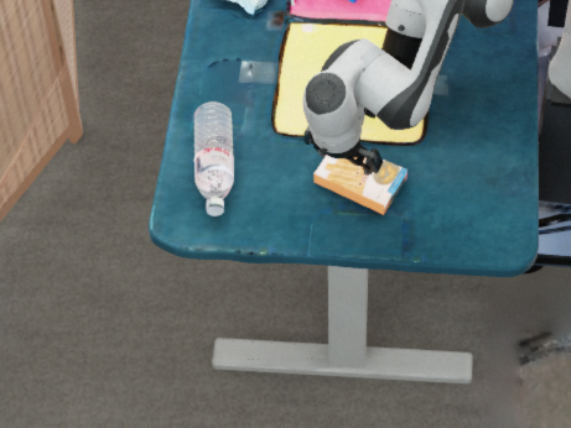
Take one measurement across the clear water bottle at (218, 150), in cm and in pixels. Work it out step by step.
True span ≈ 7.0 cm
Endpoints: (194, 150), (232, 150)
Apparent span = 232 - 194 = 38 px
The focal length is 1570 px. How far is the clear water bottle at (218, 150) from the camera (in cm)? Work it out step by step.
Distance from the camera = focal length × true span / apparent span = 1570 × 7.0 / 38 = 289.2 cm
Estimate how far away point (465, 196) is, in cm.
291.3
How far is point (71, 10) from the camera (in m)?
4.016
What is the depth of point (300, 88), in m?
3.054
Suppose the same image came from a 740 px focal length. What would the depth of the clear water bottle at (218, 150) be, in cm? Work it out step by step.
Distance from the camera = focal length × true span / apparent span = 740 × 7.0 / 38 = 136.3 cm
